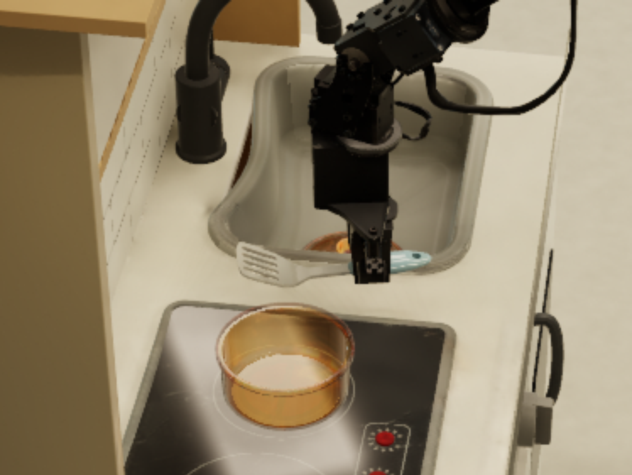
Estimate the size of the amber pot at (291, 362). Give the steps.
Physical size ≈ 8.2 cm
Edge pixels: (218, 366), (349, 366)
Size in the image = 349 − 218 = 131 px
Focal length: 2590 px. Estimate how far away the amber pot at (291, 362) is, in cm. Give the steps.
Depth = focal length × physical size / size in the image = 2590 × 8.2 / 131 = 162.1 cm
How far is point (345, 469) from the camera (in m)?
1.611
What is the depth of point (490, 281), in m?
1.765
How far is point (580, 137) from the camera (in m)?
2.799
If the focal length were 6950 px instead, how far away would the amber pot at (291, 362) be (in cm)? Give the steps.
Depth = focal length × physical size / size in the image = 6950 × 8.2 / 131 = 435.0 cm
